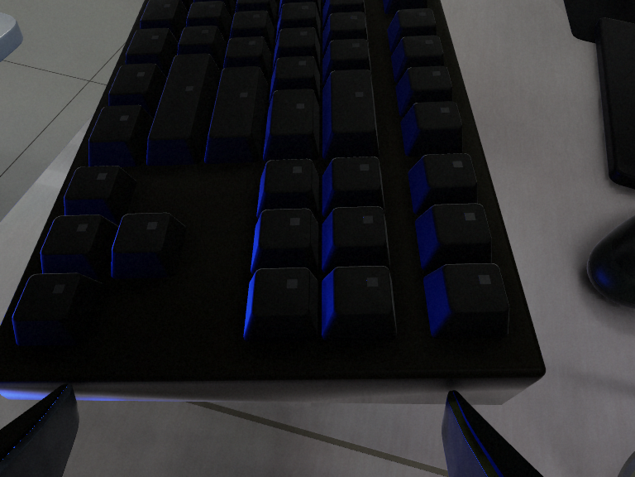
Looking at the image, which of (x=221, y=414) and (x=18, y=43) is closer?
(x=221, y=414)

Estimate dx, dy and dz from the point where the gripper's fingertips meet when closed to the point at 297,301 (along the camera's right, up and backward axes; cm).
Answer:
(0.9, 2.6, 0.5)

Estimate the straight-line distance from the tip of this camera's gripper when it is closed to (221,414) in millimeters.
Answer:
115

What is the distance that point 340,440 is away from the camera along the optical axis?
0.709 feet

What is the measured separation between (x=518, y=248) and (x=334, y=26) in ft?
0.61

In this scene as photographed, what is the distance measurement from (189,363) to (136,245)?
1.33 inches

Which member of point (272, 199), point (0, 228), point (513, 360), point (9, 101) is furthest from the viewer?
point (9, 101)

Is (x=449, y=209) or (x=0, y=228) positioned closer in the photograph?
(x=449, y=209)

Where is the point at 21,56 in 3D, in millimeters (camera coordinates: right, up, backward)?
(-977, 600, -1562)

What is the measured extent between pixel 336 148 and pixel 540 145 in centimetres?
26.7

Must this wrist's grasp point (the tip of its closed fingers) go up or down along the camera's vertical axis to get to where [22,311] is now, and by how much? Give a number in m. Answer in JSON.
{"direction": "up", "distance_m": 0.023}

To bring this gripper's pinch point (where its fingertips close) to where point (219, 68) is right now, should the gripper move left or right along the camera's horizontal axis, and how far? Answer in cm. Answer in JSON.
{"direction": "left", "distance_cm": 2.4}

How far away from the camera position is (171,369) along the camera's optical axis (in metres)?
0.11

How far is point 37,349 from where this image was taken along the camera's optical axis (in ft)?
0.38

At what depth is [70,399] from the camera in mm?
108

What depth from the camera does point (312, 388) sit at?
4.52 inches

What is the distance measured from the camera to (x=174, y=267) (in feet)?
0.41

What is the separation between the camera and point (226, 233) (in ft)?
0.44

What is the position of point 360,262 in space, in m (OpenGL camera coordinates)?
(0.011, -0.006, -0.121)

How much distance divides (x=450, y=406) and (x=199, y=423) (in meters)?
0.14

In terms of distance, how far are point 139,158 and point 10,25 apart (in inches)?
14.32

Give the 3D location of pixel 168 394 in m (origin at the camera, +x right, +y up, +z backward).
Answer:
(-0.038, -0.040, -0.120)

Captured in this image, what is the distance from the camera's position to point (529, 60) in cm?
42.5

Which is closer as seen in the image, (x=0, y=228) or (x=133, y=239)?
(x=133, y=239)

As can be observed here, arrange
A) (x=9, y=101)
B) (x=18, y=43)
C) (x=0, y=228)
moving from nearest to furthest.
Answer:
(x=0, y=228), (x=18, y=43), (x=9, y=101)

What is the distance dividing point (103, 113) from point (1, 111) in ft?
5.09

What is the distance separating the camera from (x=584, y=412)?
0.23 m
